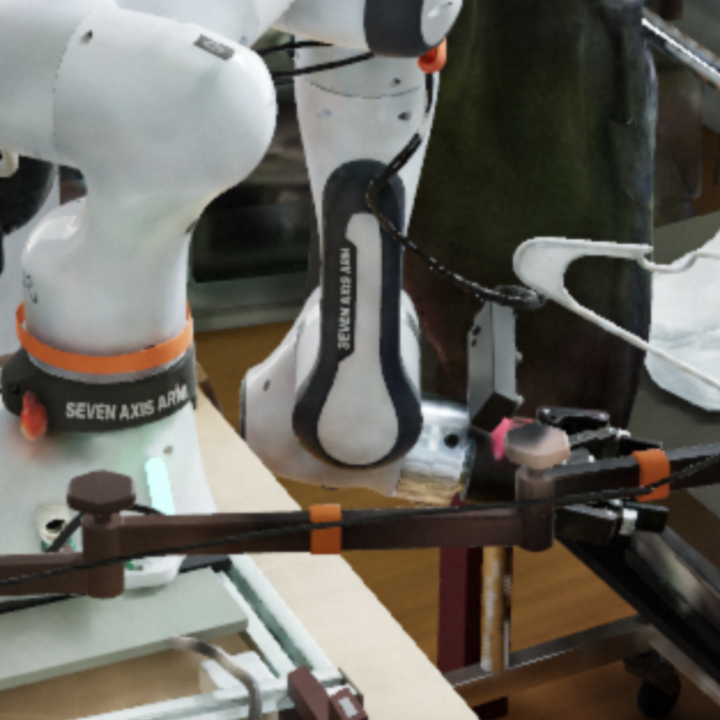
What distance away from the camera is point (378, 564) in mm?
4620

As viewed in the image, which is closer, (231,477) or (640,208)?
(231,477)

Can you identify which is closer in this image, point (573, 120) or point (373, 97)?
point (373, 97)

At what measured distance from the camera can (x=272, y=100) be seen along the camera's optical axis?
302.5 cm

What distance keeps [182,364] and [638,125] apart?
0.70m

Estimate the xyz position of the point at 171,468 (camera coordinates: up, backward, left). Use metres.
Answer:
(-0.074, -3.144, 0.129)

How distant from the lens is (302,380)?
139.09 inches

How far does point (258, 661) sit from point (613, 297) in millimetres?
806

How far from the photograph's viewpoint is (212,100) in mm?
2978

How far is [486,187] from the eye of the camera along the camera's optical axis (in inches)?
149.95

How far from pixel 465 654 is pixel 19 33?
1415 millimetres

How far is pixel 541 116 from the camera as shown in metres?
3.76

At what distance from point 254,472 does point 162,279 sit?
1.000 feet

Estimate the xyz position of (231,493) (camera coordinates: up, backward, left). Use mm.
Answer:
(-96, -3327, 93)

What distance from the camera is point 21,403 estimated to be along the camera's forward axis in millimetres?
3133

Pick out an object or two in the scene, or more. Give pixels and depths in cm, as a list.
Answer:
- white hanger [541,261]: 356.8 cm

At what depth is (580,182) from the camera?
12.359ft

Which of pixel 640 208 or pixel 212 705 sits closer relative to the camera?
pixel 212 705
